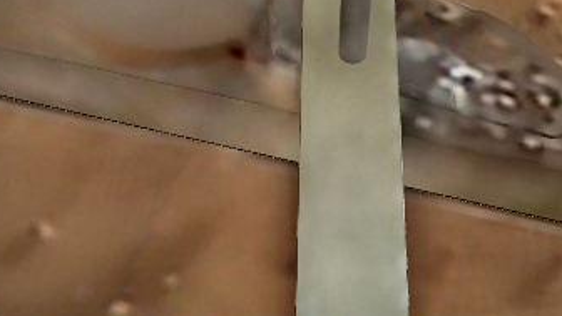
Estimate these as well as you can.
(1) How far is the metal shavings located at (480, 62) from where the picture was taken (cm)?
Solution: The metal shavings located at (480, 62) sits about 22.3cm away.
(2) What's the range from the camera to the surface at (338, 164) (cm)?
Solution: Approximately 20.3cm.
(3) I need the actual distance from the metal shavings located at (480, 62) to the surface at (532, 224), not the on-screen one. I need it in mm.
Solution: Just about 40mm.
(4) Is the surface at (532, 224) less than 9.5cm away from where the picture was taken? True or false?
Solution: false
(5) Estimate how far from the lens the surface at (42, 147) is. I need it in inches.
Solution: Somewhere near 8.4in.
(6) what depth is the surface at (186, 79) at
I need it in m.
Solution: Depth: 0.223m.
